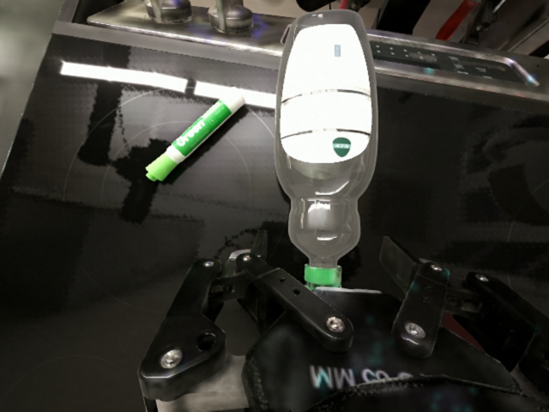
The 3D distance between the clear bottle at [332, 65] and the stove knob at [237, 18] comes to 14.5 cm.
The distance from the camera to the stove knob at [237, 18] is 22.9 cm.
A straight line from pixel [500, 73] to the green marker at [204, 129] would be 35.4 cm long.
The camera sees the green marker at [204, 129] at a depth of 20.2 cm.
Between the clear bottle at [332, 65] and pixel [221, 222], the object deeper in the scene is pixel [221, 222].
